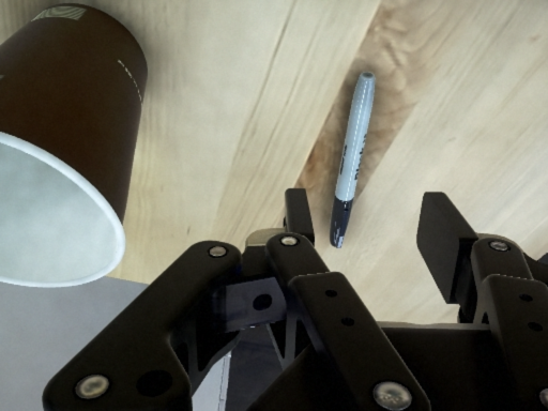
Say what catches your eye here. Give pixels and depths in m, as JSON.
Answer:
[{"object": "grey pen", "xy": [364, 89], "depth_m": 0.242}]

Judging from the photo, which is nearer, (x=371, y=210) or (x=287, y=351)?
(x=287, y=351)

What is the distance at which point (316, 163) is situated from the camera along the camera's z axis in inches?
11.57

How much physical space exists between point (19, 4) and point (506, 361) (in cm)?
24.6

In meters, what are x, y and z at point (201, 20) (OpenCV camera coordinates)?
(-0.034, -0.088, 0.229)

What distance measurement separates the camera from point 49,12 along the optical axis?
0.712 feet

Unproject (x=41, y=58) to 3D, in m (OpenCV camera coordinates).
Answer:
(-0.089, -0.056, 0.185)

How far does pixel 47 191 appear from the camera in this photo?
23.3cm

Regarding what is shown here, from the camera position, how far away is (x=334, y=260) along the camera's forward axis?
367 millimetres

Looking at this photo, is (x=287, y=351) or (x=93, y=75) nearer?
(x=287, y=351)

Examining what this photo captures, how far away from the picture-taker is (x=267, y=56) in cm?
24.2

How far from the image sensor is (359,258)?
1.195 ft

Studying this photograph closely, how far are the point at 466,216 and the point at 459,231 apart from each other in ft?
0.661

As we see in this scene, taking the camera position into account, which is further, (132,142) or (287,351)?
(132,142)

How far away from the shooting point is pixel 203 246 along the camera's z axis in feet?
0.400

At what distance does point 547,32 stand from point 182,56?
0.575 ft

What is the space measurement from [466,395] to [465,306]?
55mm

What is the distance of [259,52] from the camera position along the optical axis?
240 mm
